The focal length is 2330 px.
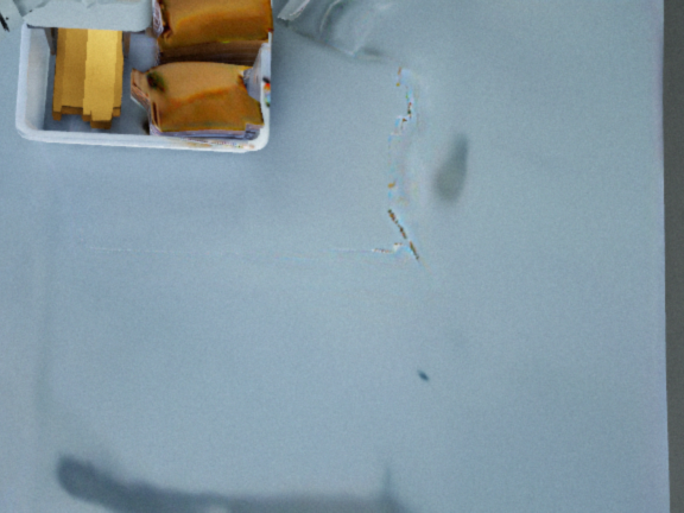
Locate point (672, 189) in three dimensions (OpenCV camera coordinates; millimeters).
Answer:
(523, -106, 3696)

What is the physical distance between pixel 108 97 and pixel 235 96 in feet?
0.575

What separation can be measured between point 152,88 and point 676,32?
126.3cm

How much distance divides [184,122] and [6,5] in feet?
1.077

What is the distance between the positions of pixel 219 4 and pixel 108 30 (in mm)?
153

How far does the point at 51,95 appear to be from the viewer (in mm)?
2885

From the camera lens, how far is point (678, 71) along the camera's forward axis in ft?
12.340

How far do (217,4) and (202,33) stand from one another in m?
0.041

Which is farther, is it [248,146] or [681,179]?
[681,179]

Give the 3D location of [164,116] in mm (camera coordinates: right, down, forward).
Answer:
(-212, -167, 2787)

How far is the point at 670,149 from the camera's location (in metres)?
3.718

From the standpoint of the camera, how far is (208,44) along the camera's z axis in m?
2.832

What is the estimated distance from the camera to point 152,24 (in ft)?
9.593

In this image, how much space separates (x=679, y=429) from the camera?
3.571 m

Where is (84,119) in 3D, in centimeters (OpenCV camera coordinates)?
(-31.7, -16.9, 287.2)

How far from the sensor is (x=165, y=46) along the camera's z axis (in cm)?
283.4

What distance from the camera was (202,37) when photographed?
9.295 feet

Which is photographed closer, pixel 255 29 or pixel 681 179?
pixel 255 29

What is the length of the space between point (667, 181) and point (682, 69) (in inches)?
7.68

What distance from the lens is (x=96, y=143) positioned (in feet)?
9.130

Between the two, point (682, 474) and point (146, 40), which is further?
point (682, 474)
